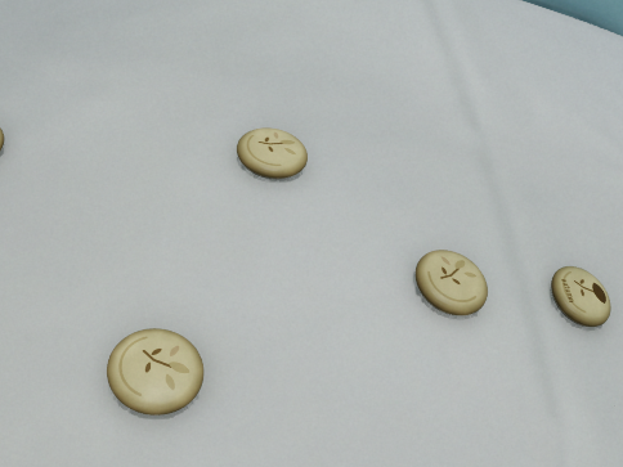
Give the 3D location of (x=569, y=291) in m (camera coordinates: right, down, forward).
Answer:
(0.089, 0.018, 0.202)

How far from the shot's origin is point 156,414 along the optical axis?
14.5 cm

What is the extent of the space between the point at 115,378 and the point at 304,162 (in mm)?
102

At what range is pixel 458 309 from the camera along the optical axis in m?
0.187

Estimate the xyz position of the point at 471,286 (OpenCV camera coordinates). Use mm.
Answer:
(51, 16, 192)

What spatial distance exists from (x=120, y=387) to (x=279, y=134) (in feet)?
0.364

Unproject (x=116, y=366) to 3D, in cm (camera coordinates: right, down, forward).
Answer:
(-4.9, 3.3, 14.9)

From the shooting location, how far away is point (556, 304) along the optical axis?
202 mm

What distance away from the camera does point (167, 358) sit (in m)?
0.153

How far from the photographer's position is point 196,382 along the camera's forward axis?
0.497ft

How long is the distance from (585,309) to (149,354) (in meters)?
0.142

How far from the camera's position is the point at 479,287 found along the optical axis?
19.3cm

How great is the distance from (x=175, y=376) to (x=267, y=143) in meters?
0.095

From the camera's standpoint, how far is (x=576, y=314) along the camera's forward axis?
0.197 meters

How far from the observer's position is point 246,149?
212mm

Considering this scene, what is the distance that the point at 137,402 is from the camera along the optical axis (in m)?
0.144
